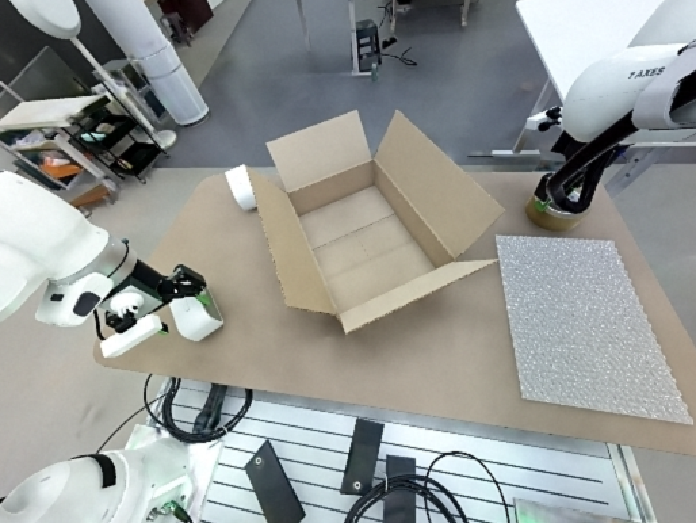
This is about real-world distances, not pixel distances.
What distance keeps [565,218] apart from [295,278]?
587mm

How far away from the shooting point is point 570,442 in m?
0.52

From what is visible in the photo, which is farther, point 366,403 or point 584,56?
point 584,56

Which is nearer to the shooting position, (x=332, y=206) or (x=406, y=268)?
(x=406, y=268)

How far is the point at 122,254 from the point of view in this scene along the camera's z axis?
37.2 centimetres

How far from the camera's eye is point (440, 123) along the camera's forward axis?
2162 mm

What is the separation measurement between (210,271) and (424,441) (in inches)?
25.01

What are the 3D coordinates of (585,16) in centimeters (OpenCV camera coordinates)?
(110.0, -113.7, 108.8)

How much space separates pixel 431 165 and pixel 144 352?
0.74m

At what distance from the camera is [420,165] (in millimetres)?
510

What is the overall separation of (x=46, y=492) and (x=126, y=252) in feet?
1.07

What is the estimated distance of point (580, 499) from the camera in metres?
0.48

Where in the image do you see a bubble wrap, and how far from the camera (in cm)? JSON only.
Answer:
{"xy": [591, 350], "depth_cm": 46.4}

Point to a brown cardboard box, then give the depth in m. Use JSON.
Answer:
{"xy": [378, 258], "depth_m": 0.602}

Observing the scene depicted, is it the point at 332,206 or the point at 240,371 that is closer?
the point at 240,371

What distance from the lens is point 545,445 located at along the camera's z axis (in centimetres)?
52.2

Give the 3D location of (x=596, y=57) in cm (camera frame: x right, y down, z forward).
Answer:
(97.6, -80.6, 93.2)

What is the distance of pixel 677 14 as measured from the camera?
0.26 m

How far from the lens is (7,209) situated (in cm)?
26.5
